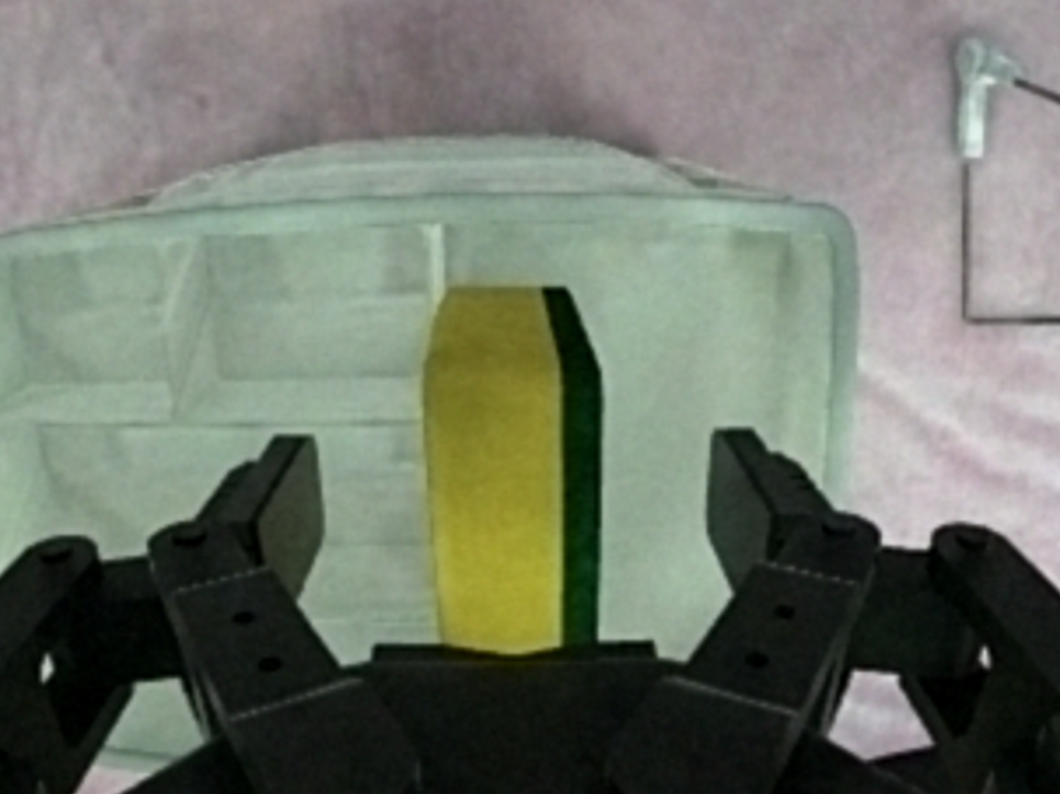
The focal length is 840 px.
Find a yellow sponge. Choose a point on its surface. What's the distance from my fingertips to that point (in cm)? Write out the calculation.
Where the fingertips would meet: pixel (513, 477), depth ≈ 15.4 cm
Yellow sponge: pixel (533, 473), depth ≈ 13.5 cm
Forward = object depth - fingertip depth = 13.5 - 15.4 = -1.9 cm
Right of the fingertips ≈ 0.3 cm
Down from the fingertips ≈ -0.3 cm
Total distance = √(forward² + right² + down²) = √((-1.9)² + 0.3² + (-0.3)²) = 1.9 cm
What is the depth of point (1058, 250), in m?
0.388
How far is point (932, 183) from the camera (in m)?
0.381
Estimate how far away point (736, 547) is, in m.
0.131
